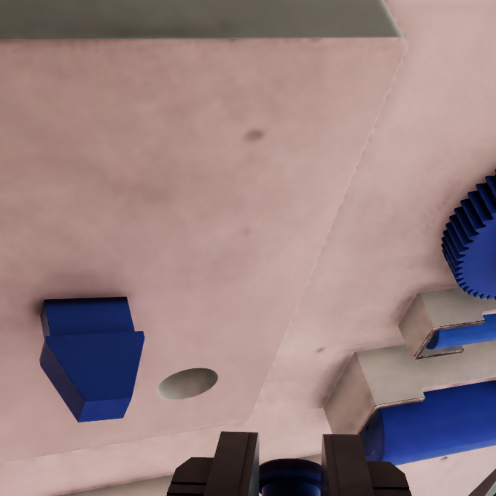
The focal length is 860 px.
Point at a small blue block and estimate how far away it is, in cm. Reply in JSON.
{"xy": [97, 390], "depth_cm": 17.6}
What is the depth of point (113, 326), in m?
0.188
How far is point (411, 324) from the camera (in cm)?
26.8
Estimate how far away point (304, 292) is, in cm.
24.2
